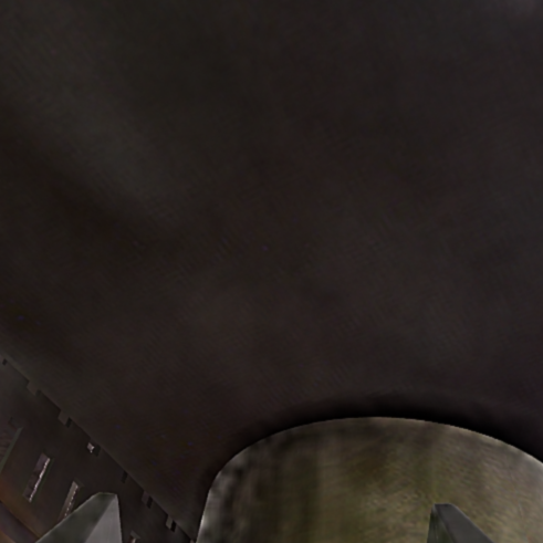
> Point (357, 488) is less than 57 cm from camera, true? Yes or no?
Yes
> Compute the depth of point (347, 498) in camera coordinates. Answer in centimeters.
27.2 cm
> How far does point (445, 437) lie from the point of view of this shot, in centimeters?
29.4 cm
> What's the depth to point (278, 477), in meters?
0.296 m
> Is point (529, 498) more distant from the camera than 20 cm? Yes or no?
Yes
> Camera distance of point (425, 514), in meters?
0.262 m
